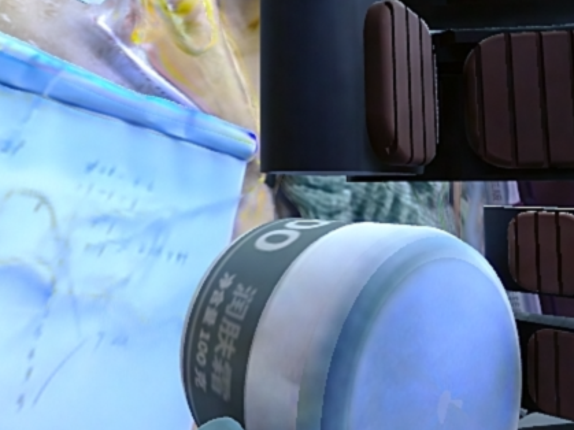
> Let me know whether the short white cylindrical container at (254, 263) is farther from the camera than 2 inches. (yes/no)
Yes
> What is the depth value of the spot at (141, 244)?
10.9 inches
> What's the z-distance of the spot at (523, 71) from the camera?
2.4 inches
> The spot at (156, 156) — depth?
11.0 inches
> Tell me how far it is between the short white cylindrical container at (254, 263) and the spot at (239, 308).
0.4 inches
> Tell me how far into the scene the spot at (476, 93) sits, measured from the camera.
2.4 inches
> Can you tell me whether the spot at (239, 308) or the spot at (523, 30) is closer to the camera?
The spot at (523, 30)
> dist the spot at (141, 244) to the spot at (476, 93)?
9.6 inches
